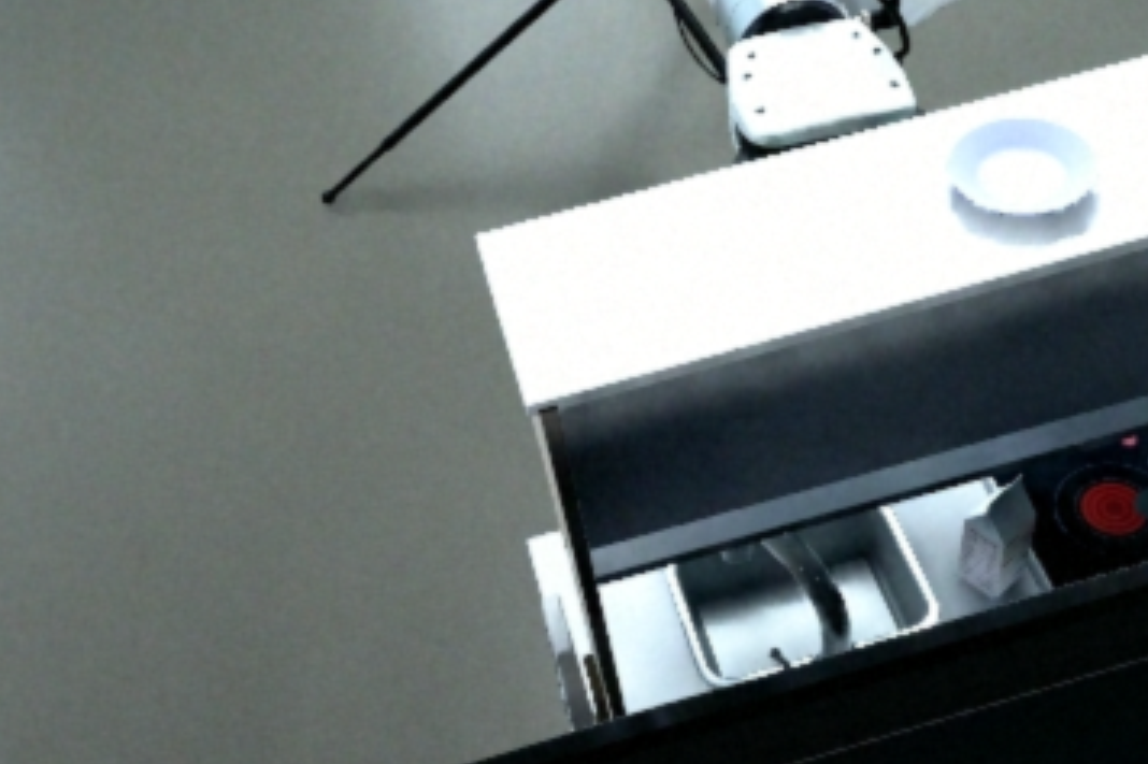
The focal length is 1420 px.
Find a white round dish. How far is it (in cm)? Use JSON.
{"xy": [981, 162], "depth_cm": 70.5}
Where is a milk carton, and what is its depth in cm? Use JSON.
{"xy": [981, 556], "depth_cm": 106.4}
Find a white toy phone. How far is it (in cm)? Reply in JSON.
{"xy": [572, 688], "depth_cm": 90.8}
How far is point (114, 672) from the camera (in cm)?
175.4
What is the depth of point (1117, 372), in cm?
75.7
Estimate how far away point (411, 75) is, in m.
2.416
